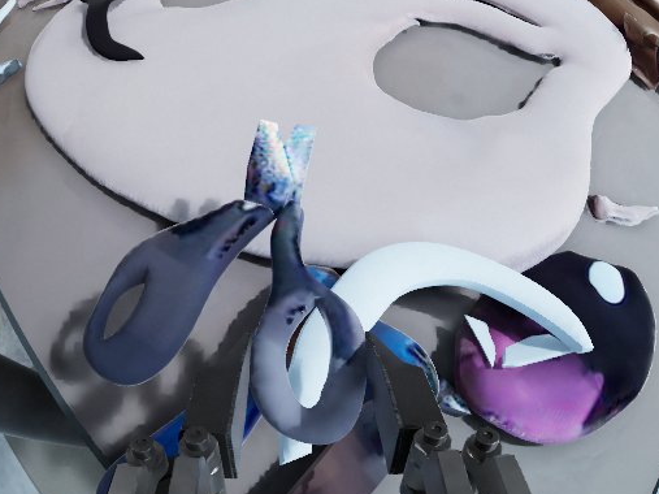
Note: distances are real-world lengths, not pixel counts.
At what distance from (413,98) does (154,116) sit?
256 mm

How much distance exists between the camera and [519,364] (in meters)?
0.236

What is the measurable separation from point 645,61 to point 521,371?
566 mm

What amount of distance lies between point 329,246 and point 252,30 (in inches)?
11.48

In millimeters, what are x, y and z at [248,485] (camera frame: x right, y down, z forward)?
(-46, 147, 221)

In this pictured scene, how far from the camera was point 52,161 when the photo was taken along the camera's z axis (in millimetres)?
334

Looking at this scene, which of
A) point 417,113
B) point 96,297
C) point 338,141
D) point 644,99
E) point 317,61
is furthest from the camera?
point 644,99

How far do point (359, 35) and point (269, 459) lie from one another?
0.411 meters

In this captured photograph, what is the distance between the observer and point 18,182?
0.320 m

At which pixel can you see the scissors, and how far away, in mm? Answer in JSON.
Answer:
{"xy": [169, 290], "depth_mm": 149}

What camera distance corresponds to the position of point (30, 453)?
78.1 centimetres

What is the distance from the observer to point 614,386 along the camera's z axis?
0.232m

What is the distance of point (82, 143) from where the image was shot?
322mm

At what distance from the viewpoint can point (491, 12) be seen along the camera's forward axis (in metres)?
0.476

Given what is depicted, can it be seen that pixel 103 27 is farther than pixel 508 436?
Yes

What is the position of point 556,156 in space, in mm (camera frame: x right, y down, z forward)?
(212, -79, 336)

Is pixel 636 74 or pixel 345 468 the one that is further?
pixel 636 74

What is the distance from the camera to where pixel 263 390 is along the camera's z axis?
0.136 m
